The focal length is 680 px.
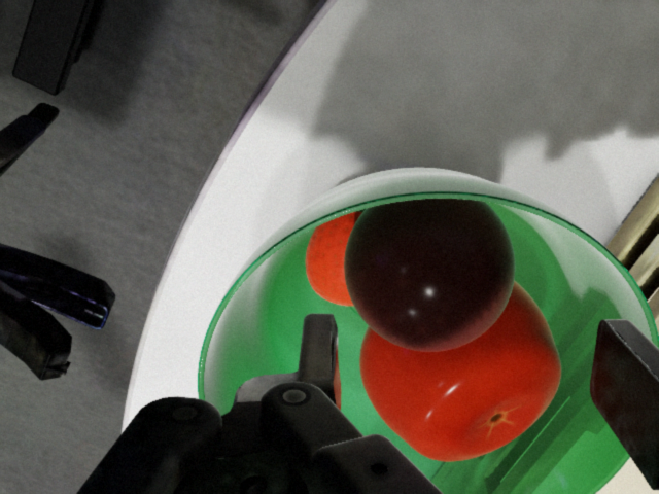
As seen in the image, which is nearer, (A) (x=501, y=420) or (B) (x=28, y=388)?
(A) (x=501, y=420)

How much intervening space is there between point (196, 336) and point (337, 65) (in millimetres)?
142

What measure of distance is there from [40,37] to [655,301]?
0.833 metres

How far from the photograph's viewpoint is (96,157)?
105.8cm

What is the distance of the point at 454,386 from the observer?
23.0 cm

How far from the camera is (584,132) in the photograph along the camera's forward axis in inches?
10.61

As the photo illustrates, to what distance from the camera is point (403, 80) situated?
26.0 cm

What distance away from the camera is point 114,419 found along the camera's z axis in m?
1.322

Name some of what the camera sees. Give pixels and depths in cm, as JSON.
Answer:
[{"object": "dark red plum", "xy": [411, 267], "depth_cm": 19.6}]

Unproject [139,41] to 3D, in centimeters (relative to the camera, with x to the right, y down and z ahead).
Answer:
(-27.1, -29.3, 97.1)

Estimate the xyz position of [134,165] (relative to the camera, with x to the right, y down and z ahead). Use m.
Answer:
(-0.304, -0.128, 1.064)

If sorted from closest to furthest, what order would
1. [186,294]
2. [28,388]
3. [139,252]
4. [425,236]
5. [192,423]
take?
[192,423], [425,236], [186,294], [139,252], [28,388]

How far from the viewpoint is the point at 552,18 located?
249 millimetres

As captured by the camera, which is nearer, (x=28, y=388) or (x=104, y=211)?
(x=104, y=211)

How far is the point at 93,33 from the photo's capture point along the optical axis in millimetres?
966

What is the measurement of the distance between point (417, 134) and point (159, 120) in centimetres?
82.6

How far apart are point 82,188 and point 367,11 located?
3.046 ft

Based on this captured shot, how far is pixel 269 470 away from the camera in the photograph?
0.116 m
